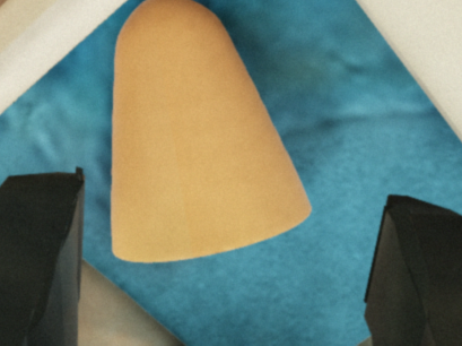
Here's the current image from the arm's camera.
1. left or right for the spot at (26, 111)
Left.
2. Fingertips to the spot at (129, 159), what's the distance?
Around 2.2 cm, I'd say.
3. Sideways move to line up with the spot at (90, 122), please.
2.5 cm left to line up with the spot at (90, 122).
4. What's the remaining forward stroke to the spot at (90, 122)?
Approximately 3.7 cm.
